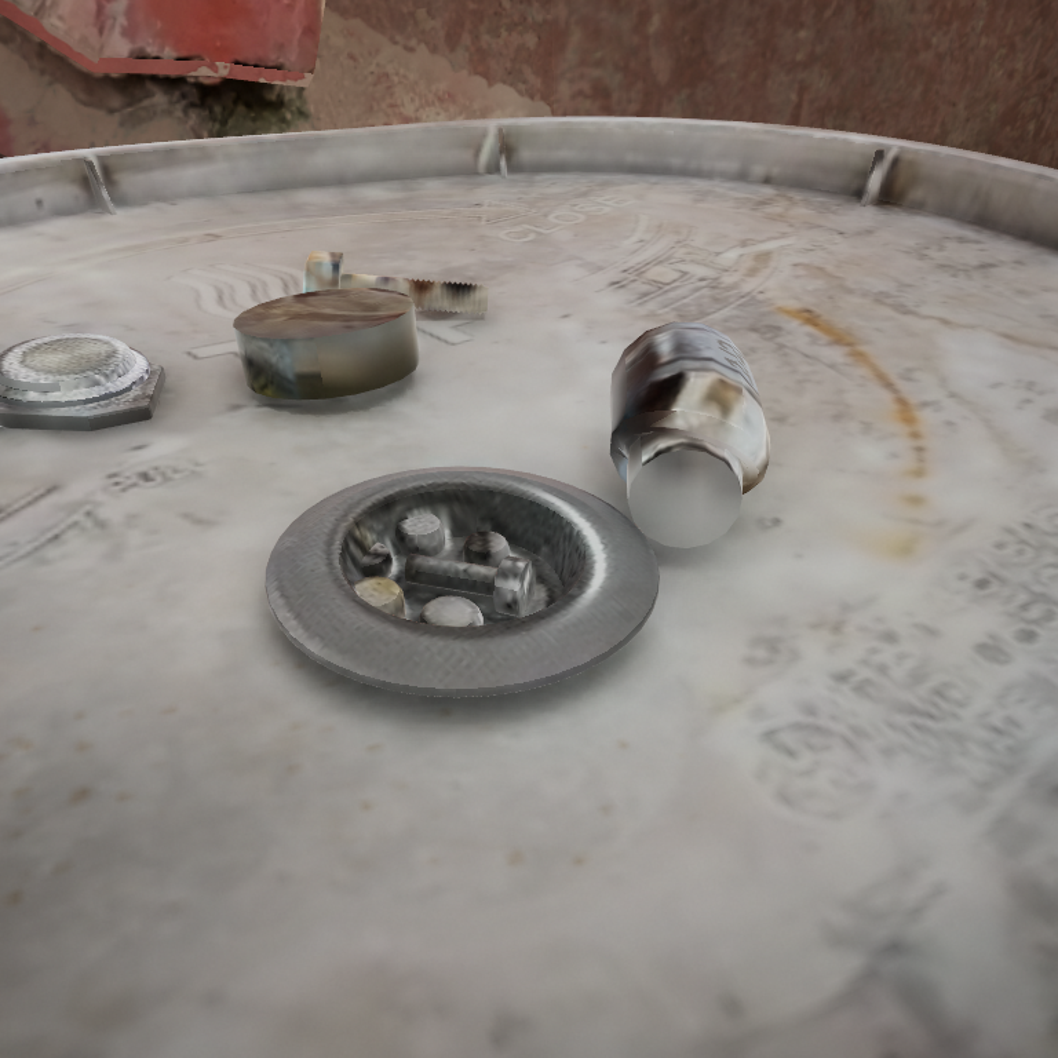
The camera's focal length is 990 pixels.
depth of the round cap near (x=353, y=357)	22 centimetres
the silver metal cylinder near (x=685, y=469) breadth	3 centimetres
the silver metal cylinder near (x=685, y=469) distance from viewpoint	17 centimetres
